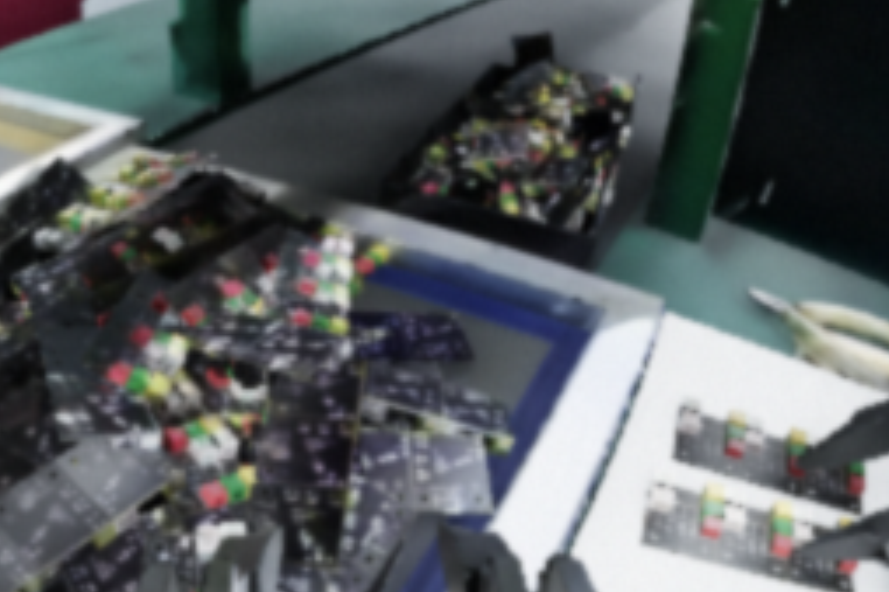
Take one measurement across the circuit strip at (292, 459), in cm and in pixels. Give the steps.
True span ≈ 3.9 cm
Endpoints: (259, 455), (353, 468)
Span in pixels = sqrt((353 - 259)^2 + (468 - 455)^2) = 95 px
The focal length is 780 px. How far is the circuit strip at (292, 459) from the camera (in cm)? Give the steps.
Depth = focal length * true span / span in pixels = 780 * 3.9 / 95 = 32.0 cm
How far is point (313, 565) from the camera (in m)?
0.285
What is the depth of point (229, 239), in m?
0.442
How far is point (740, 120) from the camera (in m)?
0.504
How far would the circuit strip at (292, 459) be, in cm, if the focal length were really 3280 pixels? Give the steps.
Depth = focal length * true span / span in pixels = 3280 * 3.9 / 95 = 134.7 cm
